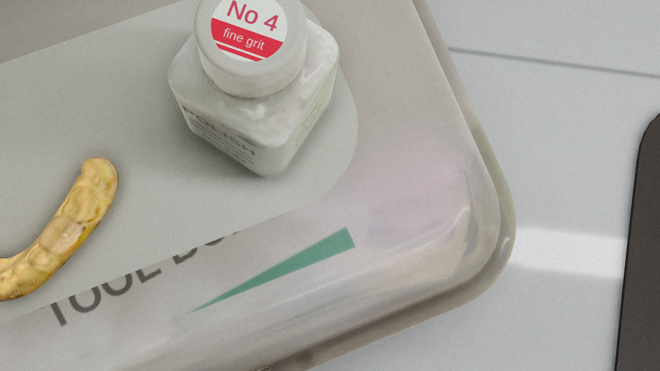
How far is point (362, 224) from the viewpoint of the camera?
0.249m

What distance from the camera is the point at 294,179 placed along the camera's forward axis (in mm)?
249

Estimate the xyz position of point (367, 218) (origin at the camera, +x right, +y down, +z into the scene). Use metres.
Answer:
(0.013, 0.011, 0.250)

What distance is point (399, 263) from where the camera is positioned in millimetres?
257

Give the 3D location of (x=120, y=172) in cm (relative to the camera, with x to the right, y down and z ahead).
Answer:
(-7.3, -0.5, 24.7)

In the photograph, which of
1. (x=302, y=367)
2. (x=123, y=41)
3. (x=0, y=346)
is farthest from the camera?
(x=302, y=367)

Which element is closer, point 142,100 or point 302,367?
point 142,100

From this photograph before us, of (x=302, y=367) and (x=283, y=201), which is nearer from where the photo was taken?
(x=283, y=201)

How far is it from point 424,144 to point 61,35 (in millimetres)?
137

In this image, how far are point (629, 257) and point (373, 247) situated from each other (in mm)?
189

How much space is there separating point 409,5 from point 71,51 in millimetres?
132

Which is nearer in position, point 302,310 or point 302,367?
point 302,310

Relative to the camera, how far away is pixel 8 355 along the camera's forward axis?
0.773 ft

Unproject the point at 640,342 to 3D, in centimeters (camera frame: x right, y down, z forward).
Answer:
(16.1, 8.2, 36.7)

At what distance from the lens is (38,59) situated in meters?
0.253

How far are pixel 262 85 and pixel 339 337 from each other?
12.9 centimetres

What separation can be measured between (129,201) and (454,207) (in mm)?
116

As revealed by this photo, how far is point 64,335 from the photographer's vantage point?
23.8cm

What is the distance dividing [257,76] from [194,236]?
8.1 cm

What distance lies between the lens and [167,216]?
0.802 ft

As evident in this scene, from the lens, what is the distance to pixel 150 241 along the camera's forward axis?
24.3 cm

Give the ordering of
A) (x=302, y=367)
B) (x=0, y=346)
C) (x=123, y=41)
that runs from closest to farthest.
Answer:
(x=0, y=346)
(x=123, y=41)
(x=302, y=367)

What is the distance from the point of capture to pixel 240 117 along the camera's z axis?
8.01 inches
